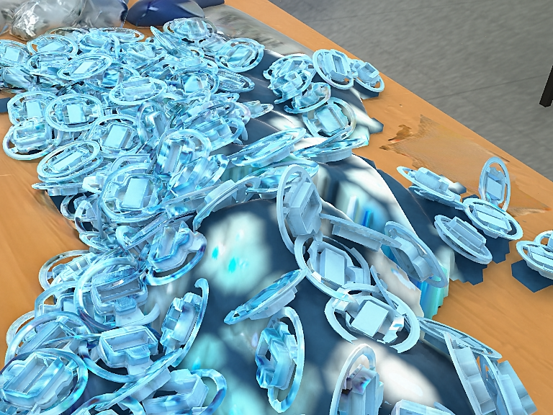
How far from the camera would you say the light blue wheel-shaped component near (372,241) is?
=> It's about 85 cm away.
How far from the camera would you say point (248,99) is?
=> It's about 142 cm away.
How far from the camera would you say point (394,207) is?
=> It's about 99 cm away.
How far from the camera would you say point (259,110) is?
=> It's about 130 cm away.
